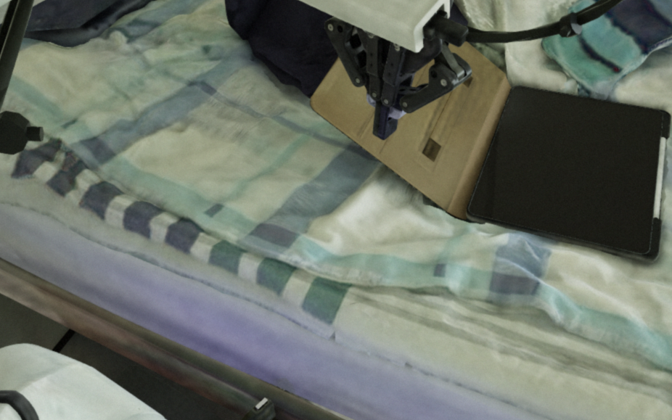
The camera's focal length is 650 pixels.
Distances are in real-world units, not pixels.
**How much is the distance from point 48,67 to point 406,304? Tell me briefly.**
The estimated distance from point 406,304 to point 48,67 is 656 millimetres.

**What's the camera depth reading for point 48,67? Tell me briefly.**
Looking through the camera, point 48,67 is about 972 millimetres away.

**How far does the camera sit from point 617,357? Tell me briefly.**
The camera's distance to point 617,357 comes out to 651 millimetres.

**Does the camera see point 395,50 at a greater distance than point 406,304?**
no

**How far does the camera sit from point 670,230? Answer in a sentence.**
The estimated depth of point 670,230 from the camera is 766 millimetres.

**Find the depth of point 601,39. Tell me briefly.**
The camera's distance to point 601,39 comes out to 989 millimetres.

**I need to know if point 6,278 is closer than 2000 millimetres to the camera.**
yes

**I'd like to know the distance between point 617,357 and point 395,50. Answer in a sentence.**
The direct distance between point 617,357 and point 395,50 works out to 399 millimetres.

